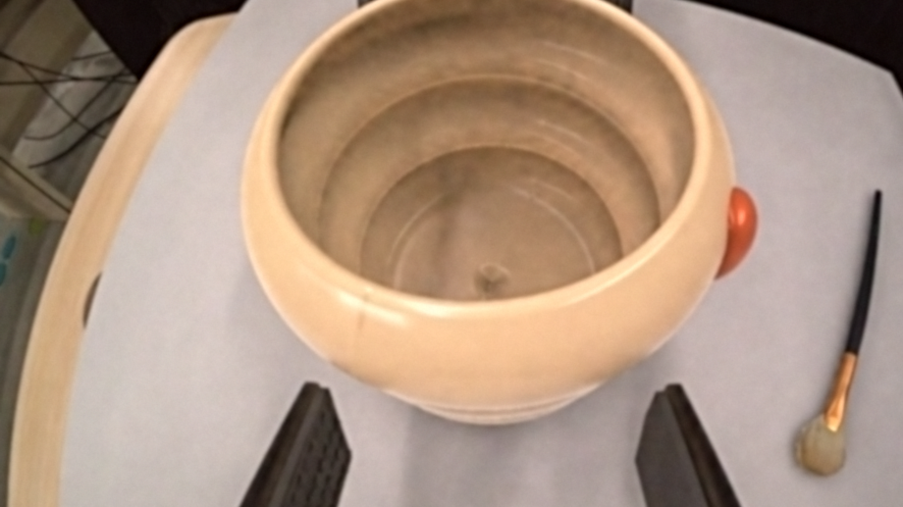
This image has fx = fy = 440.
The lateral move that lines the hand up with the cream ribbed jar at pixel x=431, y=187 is 2.6 centimetres to the left.
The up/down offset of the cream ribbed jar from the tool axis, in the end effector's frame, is 2.3 centimetres up.
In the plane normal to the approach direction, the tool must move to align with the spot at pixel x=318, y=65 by 4.4 centimetres to the left and 7.6 centimetres up.
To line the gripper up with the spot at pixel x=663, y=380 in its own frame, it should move 6.2 centimetres to the right and 3.3 centimetres down.
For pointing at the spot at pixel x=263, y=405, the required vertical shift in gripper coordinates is down.
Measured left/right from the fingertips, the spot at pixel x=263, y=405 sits 9.0 centimetres to the left.
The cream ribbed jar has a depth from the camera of 17.3 centimetres.
